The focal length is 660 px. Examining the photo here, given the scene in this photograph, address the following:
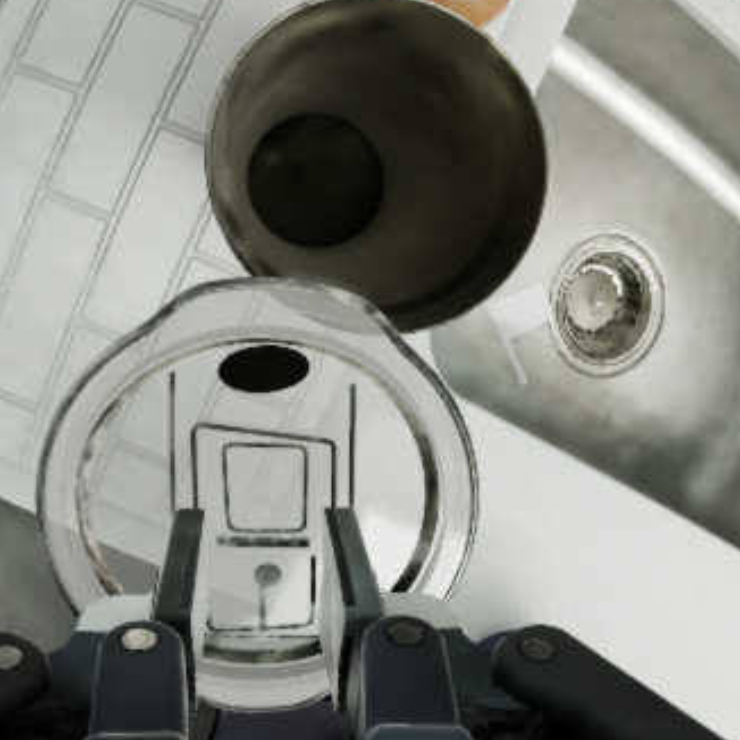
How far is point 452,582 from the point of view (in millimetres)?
133

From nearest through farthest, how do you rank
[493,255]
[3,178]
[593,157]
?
[493,255] < [3,178] < [593,157]

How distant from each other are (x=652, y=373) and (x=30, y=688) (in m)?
0.548

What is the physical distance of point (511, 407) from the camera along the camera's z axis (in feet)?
1.618

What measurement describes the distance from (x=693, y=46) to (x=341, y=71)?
29.6 cm

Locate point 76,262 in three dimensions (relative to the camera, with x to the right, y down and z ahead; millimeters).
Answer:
(-131, -50, 274)

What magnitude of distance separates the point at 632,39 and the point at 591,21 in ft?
0.104

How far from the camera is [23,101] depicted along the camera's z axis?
0.821ft

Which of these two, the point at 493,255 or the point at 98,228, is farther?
the point at 98,228

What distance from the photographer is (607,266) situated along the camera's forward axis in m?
0.534

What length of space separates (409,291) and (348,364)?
2.84 inches

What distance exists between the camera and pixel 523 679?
0.081m

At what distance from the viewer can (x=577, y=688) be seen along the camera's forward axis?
0.078 m

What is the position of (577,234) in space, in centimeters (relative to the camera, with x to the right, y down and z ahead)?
(16.3, -10.4, 49.1)

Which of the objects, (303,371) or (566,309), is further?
(566,309)

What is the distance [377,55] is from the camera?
189 mm

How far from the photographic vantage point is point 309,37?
16.5cm
